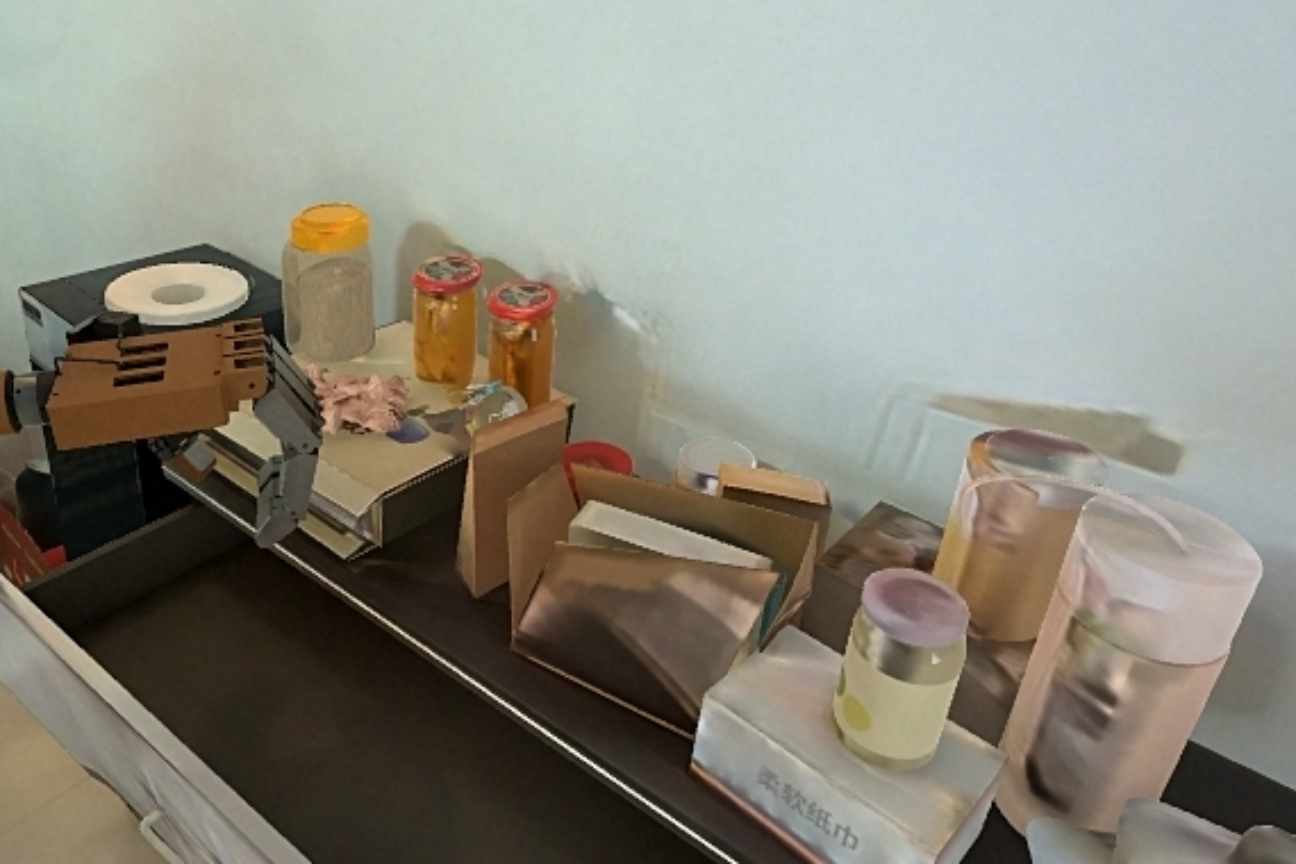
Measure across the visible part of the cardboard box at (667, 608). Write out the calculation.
Actual size ≈ 22.0 cm
Edge pixels: (509, 568), (774, 635)
Apparent size = √((774 − 509)² + (635 − 568)²) = 273 px
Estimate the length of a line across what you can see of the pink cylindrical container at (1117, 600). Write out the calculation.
Actual size ≈ 20.6 cm
Edge pixels: (1103, 488), (1142, 797)
Apparent size = √((1142 − 1103)² + (797 − 488)²) = 311 px
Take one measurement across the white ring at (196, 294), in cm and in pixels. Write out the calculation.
Actual size ≈ 17.7 cm
Edge pixels: (104, 294), (247, 294)
Apparent size = 247 − 104 = 143 px
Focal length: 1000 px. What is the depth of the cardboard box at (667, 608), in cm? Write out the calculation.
Depth = focal length × actual size / apparent size = 1000 × 22.0 / 273 = 80.6 cm
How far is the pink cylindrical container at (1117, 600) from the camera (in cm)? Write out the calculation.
Depth = focal length × actual size / apparent size = 1000 × 20.6 / 311 = 66.2 cm
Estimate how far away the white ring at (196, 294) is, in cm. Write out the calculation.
Depth = focal length × actual size / apparent size = 1000 × 17.7 / 143 = 123.8 cm
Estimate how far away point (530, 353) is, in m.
1.01
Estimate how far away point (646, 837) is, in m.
0.84
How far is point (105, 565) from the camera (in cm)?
100.9
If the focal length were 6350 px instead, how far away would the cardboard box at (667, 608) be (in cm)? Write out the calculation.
Depth = focal length × actual size / apparent size = 6350 × 22.0 / 273 = 511.7 cm
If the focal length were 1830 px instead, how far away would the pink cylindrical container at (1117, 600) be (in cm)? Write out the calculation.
Depth = focal length × actual size / apparent size = 1830 × 20.6 / 311 = 121.2 cm
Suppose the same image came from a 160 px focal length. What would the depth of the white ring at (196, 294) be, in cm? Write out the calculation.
Depth = focal length × actual size / apparent size = 160 × 17.7 / 143 = 19.8 cm
